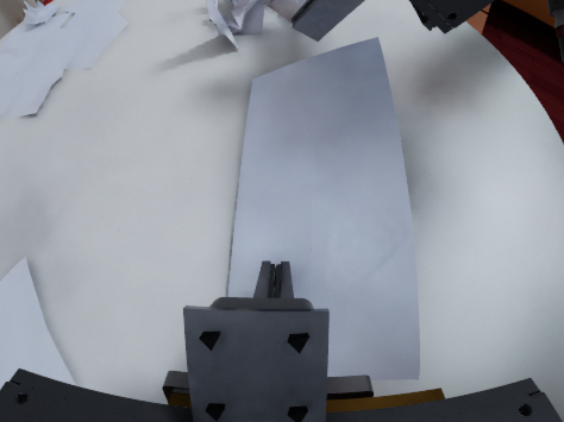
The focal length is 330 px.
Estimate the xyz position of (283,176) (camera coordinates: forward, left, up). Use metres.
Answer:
(0.197, -0.001, 0.021)

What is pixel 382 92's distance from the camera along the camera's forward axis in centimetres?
18.5

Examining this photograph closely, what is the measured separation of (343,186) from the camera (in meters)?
0.175

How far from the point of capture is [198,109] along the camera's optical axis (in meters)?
0.246

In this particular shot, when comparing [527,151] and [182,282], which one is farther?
[527,151]

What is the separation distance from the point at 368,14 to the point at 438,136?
0.159m

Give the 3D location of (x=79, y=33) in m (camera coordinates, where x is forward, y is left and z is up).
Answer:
(0.301, 0.240, 0.205)

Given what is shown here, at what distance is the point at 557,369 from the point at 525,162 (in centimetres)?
16.4

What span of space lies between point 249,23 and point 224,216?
185mm

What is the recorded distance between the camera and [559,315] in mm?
172

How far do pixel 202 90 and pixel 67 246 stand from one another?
161 millimetres

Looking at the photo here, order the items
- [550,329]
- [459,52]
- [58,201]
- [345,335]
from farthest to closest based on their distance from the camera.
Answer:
[459,52] → [58,201] → [550,329] → [345,335]

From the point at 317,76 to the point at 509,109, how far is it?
184 millimetres

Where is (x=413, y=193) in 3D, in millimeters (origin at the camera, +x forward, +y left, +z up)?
(213, -89, 12)

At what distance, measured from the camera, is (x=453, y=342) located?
0.174 m

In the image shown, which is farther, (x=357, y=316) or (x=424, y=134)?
(x=424, y=134)

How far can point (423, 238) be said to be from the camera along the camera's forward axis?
200 mm

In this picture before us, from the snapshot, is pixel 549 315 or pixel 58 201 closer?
pixel 549 315

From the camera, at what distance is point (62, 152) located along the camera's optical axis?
237mm

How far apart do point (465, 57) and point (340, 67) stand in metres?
0.161

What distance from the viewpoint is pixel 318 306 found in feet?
0.516

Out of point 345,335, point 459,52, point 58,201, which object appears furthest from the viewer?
point 459,52

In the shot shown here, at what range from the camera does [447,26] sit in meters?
0.141
